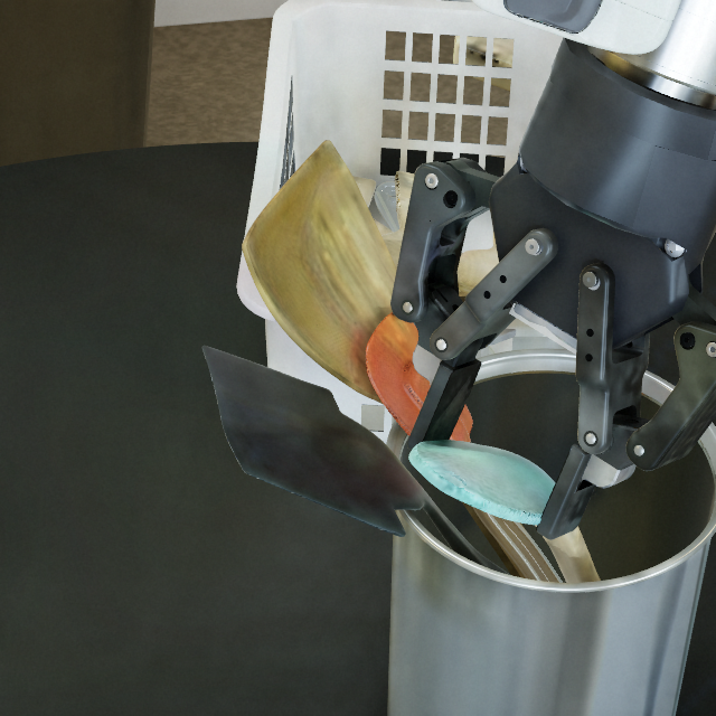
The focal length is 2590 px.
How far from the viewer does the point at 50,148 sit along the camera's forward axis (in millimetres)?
2540

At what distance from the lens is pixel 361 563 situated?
126.1 cm

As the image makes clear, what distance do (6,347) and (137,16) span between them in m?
1.13

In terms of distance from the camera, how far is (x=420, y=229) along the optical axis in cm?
93.7

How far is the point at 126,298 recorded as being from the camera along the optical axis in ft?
4.63

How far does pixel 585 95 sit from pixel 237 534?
0.46 metres

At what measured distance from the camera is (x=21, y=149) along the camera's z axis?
8.312 ft

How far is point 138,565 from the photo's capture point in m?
1.25

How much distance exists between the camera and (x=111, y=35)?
2459 millimetres

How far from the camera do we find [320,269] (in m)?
1.07

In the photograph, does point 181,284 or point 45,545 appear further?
point 181,284

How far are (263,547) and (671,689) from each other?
0.24m

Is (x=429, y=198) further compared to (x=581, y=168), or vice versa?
(x=429, y=198)

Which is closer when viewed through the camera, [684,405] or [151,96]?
[684,405]

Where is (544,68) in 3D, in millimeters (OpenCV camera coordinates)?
(104, -161, 1445)

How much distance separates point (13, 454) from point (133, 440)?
2.41 inches

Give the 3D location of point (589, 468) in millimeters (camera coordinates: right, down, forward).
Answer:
(82, 39, 921)
